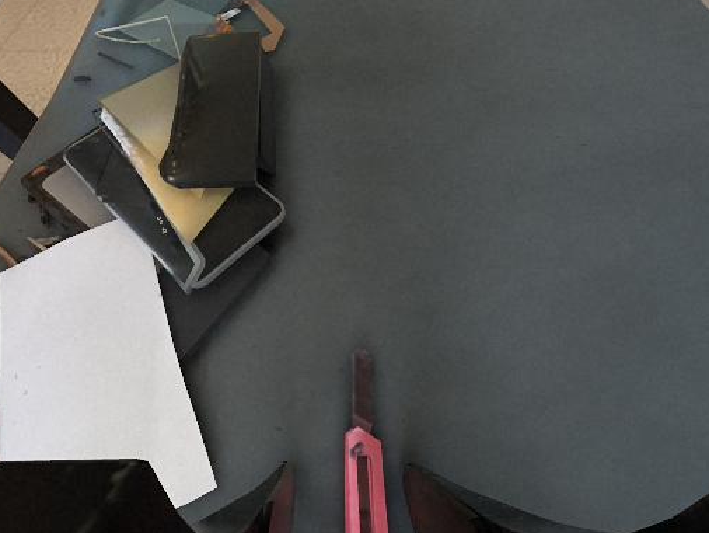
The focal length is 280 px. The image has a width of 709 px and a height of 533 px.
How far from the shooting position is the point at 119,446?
108 millimetres

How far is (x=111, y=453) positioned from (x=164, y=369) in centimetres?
4.2

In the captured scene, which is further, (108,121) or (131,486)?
(108,121)

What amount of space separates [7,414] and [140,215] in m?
0.116

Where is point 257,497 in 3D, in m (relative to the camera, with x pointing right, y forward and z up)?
(-0.028, 0.070, -0.065)

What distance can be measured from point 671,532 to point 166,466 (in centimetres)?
15.2

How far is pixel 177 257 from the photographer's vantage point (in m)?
0.138

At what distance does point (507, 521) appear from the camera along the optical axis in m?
0.061

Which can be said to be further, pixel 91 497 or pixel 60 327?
pixel 60 327

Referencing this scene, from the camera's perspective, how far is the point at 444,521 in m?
0.077

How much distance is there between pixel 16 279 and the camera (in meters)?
0.137

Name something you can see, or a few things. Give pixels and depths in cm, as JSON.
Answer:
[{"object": "translucent plastic film", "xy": [191, 20], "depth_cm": 26.4}, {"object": "pink utility knife", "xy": [359, 446], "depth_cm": 11.7}, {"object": "yellowish-tan sheet", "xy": [175, 205], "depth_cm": 15.0}, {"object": "black phone housing", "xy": [206, 129], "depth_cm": 16.8}]

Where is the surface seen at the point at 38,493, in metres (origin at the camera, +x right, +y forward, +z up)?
(-0.025, 0.017, -0.018)

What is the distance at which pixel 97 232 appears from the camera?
0.483 feet

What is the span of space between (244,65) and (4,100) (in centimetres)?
32.3

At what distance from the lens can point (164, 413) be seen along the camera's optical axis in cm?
11.4

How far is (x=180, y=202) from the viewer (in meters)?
0.152

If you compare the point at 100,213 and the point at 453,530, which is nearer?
the point at 453,530
